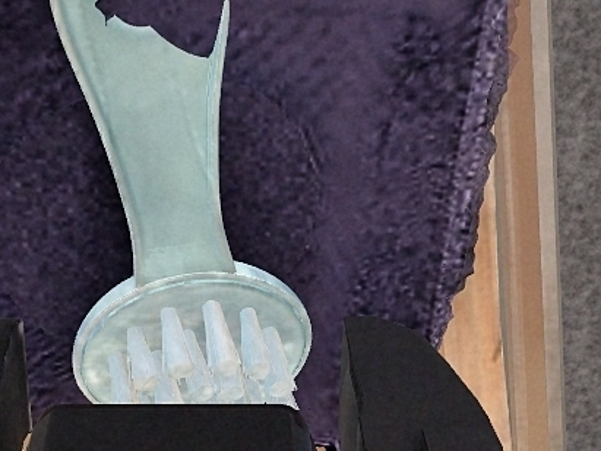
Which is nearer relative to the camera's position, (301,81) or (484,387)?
(301,81)

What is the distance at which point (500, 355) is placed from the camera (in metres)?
0.240

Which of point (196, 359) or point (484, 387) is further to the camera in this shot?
point (484, 387)

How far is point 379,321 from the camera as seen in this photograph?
7.56 inches

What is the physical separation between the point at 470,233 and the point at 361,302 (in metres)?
0.023

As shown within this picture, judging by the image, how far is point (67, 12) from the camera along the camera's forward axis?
0.189 metres

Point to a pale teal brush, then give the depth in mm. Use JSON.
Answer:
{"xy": [246, 317], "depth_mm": 200}

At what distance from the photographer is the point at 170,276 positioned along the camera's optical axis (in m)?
0.193

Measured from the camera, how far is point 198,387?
19.5 cm

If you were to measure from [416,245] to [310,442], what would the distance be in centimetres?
9.9

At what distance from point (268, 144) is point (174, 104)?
1.8 centimetres

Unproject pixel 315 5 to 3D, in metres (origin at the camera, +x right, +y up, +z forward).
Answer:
(0.002, 0.035, 0.195)

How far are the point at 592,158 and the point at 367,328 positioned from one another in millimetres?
724

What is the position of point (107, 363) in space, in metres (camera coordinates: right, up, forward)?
(-0.033, -0.024, 0.204)

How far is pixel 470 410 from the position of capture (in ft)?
0.546

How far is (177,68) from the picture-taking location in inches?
7.81

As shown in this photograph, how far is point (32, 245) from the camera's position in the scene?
211mm
